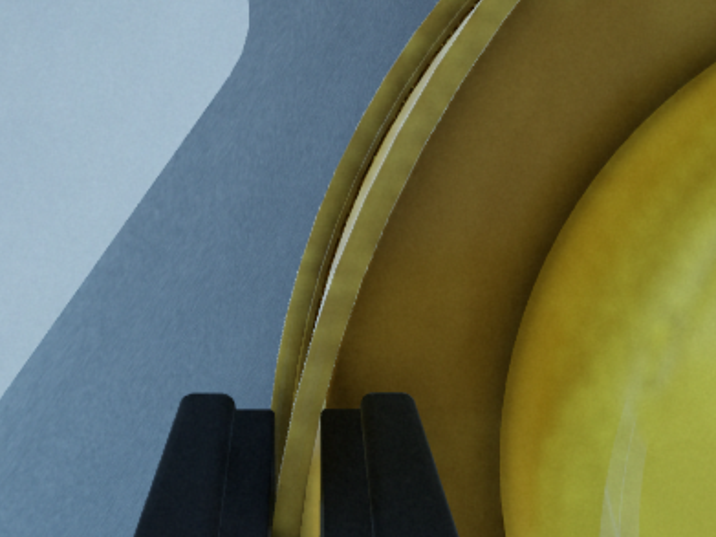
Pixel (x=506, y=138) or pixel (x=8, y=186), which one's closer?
Pixel (x=506, y=138)
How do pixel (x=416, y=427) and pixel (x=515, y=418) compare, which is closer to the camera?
Pixel (x=416, y=427)
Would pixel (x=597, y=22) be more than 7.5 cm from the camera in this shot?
Yes
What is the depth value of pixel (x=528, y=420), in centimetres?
Around 10 cm
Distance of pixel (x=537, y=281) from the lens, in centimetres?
Around 10 cm
